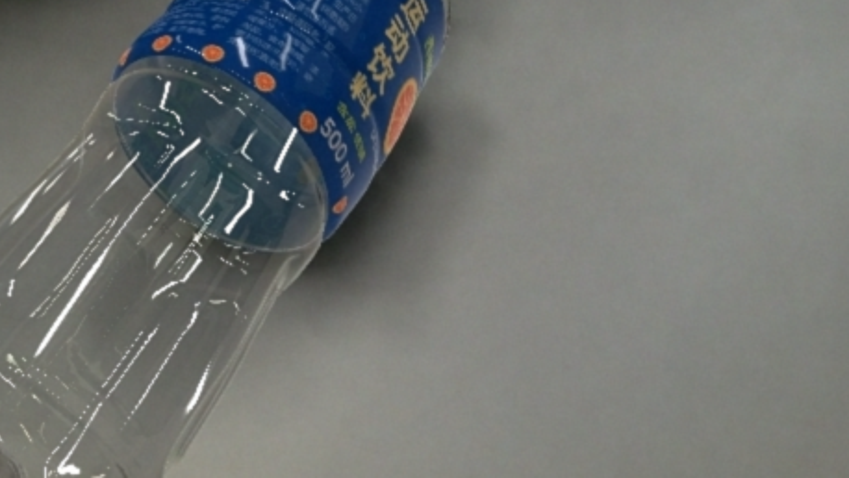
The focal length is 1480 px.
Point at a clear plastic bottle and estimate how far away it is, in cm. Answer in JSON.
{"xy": [219, 156], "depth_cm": 31.4}
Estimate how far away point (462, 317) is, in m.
0.343
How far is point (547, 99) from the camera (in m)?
0.394
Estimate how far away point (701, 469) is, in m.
0.302
